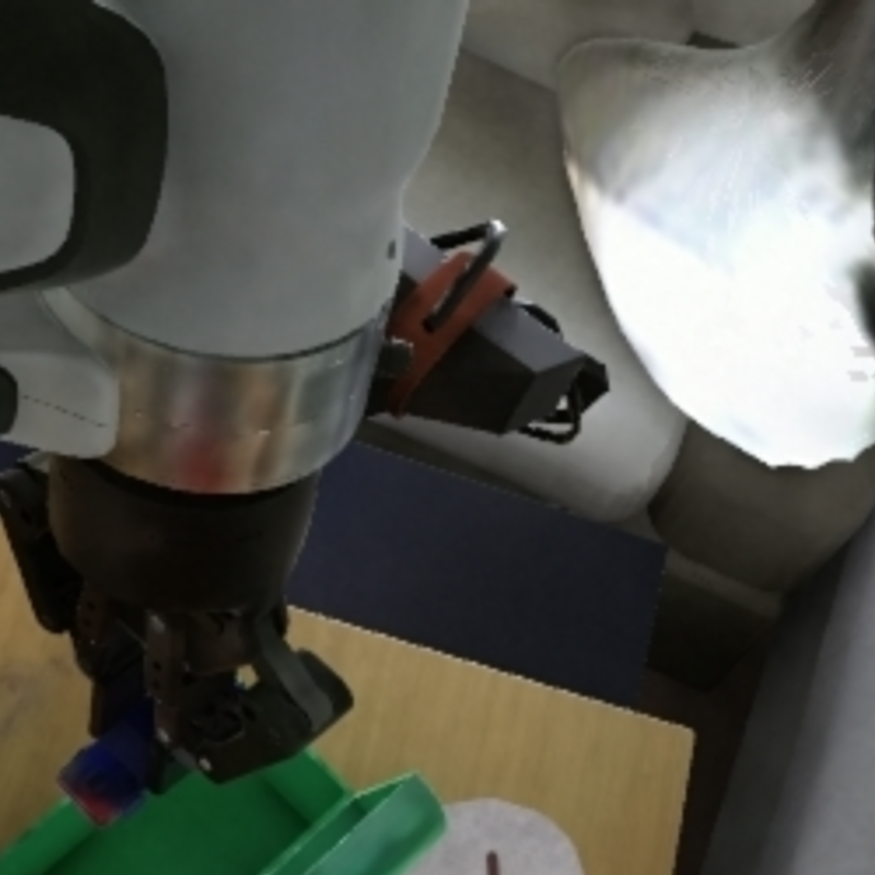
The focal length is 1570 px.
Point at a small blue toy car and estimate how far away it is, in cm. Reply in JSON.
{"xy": [117, 782], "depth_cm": 53.0}
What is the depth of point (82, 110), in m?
0.281
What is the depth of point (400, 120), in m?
0.317
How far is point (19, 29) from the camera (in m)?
0.273
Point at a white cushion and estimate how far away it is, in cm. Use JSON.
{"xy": [761, 348], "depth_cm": 135.1}
